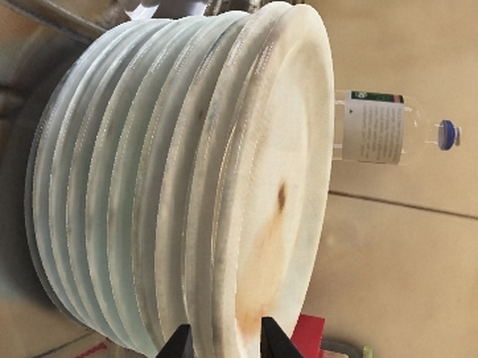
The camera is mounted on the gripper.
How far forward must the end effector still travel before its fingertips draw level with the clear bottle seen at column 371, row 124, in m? 0.213
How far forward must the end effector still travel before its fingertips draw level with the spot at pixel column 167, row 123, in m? 0.049
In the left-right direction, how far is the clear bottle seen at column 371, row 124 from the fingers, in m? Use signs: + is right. 0.118
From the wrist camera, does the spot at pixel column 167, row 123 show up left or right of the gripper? left
